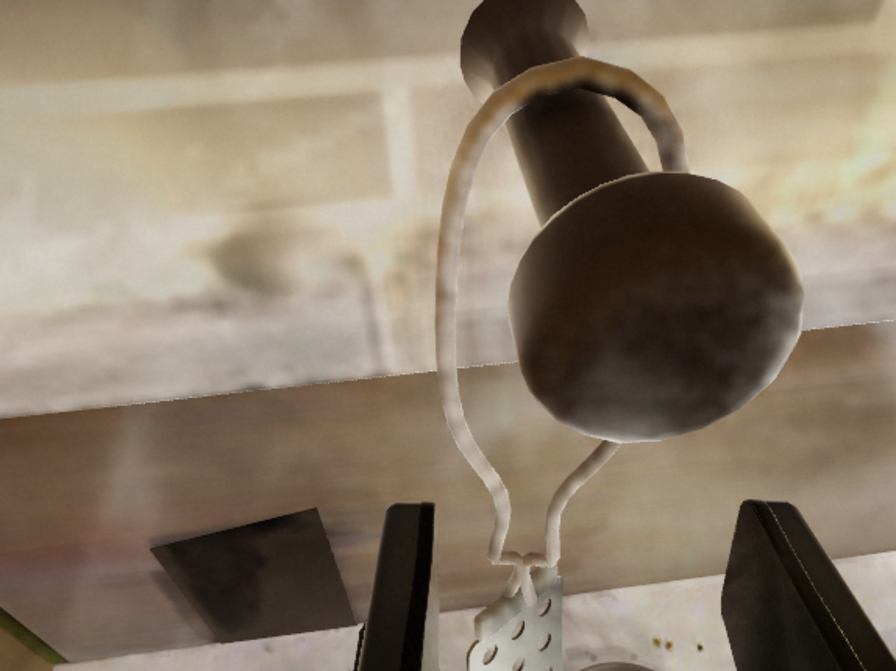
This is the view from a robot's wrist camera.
[request] I need the approach-axis distance from the fingertips to the spot at [277, 539]. [mm]
[reply] About 63 millimeters
[request] I need the approach-axis distance from the fingertips to the spot at [408, 379]. [mm]
[reply] About 51 millimeters
[request] I need the approach-axis distance from the fingertips to the spot at [380, 495]. [mm]
[reply] About 63 millimeters
[request] Would the gripper have to move left or right to meet the spot at [277, 539]?
[reply] Left
